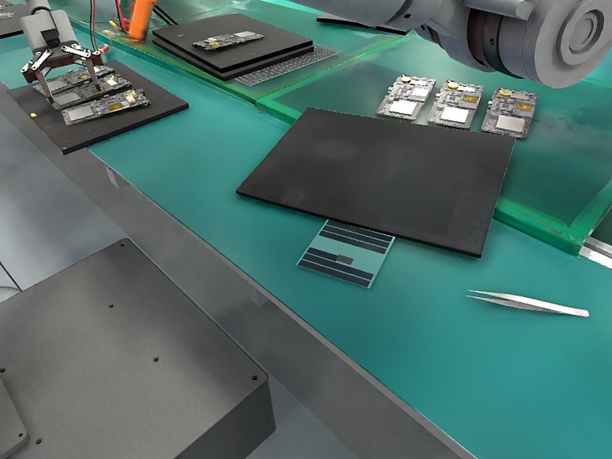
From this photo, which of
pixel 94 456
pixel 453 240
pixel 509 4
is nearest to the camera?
pixel 509 4

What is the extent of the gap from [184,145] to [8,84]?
555 mm

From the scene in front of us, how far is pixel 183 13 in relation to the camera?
1.34 m

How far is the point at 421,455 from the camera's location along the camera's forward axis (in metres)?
1.08

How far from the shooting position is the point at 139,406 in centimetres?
78.7

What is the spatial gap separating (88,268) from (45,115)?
361 millimetres

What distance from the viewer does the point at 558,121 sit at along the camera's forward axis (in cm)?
75.5

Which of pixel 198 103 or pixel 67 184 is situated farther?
pixel 67 184

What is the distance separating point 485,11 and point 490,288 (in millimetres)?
324

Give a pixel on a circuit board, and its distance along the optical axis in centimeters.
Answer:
(91, 111), 85.4 centimeters

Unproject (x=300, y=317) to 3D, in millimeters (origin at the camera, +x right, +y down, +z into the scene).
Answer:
(-6, 96, 491)

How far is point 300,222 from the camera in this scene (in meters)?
0.61

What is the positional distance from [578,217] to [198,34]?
938 millimetres

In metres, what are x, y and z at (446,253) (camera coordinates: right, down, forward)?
(0.173, 0.030, 0.555)

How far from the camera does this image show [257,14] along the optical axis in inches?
51.00

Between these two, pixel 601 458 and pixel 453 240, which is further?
pixel 453 240

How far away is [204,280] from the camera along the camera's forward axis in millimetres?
1537

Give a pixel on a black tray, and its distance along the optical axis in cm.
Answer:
(417, 193), 61.8 cm

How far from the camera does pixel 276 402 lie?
3.913ft
